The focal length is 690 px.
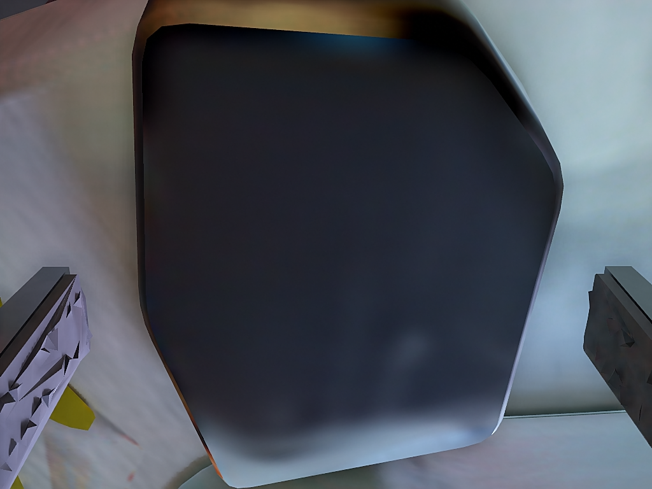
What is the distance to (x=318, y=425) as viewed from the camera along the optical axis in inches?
5.51

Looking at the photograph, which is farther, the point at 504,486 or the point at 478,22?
the point at 504,486

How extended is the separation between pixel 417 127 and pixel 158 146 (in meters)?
0.035

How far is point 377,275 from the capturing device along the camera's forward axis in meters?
0.112

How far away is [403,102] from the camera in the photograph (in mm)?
91

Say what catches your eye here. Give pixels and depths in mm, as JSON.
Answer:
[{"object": "black case", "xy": [409, 223], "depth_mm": 105}]

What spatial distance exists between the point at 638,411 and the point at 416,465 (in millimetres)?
80

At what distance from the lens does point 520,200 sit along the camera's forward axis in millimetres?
103

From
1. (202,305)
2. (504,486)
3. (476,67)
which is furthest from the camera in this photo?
(504,486)

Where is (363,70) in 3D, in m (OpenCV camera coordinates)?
(0.005, -0.022, 0.088)

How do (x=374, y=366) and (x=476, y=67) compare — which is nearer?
(x=476, y=67)

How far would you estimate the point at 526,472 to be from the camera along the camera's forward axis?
16.9cm

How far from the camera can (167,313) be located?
11.7 cm

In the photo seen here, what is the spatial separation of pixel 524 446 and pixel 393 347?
6.5 cm

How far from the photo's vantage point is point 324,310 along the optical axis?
11.8cm

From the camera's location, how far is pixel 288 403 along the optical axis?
0.443 feet

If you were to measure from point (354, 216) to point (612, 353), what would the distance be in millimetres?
46

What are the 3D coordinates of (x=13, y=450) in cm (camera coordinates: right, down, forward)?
(-4.1, 2.7, 9.0)
